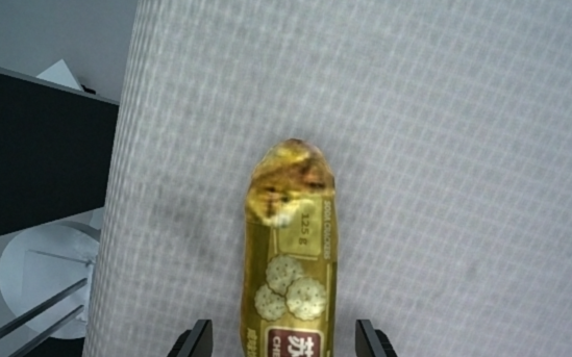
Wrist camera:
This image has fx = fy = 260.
(1) Out of pixel (60, 350) and the golden snack packet at pixel (281, 350), which is closer in?
A) the golden snack packet at pixel (281, 350) B) pixel (60, 350)
Solution: A
(2) From this vantage point, how far off is pixel (190, 345)?
A) 4.9 inches B) 9.2 inches C) 17.4 inches
Solution: A
(3) What depth does the camera see pixel (375, 349) at?
A) 4.7 inches B) 2.5 inches
Solution: A
(4) Tell me which of pixel (75, 346) and pixel (332, 221) sits nearer to the lens.
A) pixel (332, 221) B) pixel (75, 346)
Solution: A
(5) Range to pixel (251, 319)?
A) 2.8 inches B) 5.4 inches C) 1.4 inches D) 10.7 inches
Solution: B
(6) the depth at pixel (313, 220)?
A) 2.5 inches B) 5.2 inches
Solution: B
(7) Any idea how far pixel (75, 346) is from the golden snack packet at pixel (281, 350)?
A) 8.0 inches B) 25.1 inches C) 14.2 inches D) 4.6 inches
Solution: B
(8) How far is it from pixel (375, 349) over to pixel (251, 319)?
A) 1.3 inches B) 0.7 inches C) 2.5 inches
Solution: C
